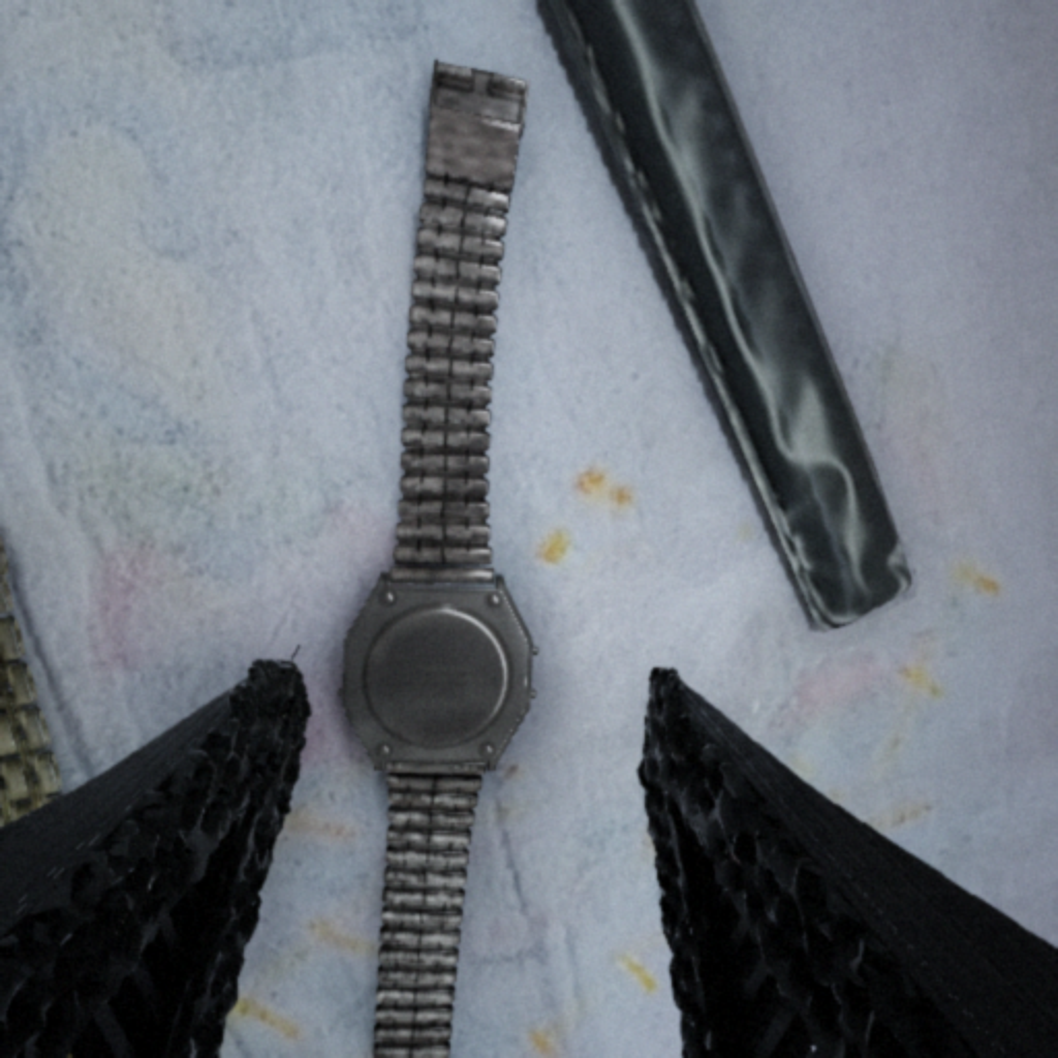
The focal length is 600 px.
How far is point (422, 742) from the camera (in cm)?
11.0
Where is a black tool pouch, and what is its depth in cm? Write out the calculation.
Location: (654, 71)
Edge pixels: (682, 319), (799, 268)
Span in pixels = √((799 − 682)² + (319 − 268)²) = 128 px
Physical span ≈ 2.2 cm
Depth = focal length × physical span / span in pixels = 600 × 2.2 / 128 = 10.3 cm
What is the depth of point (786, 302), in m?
0.108
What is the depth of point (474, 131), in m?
0.104
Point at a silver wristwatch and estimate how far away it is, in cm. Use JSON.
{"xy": [465, 672], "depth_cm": 10.9}
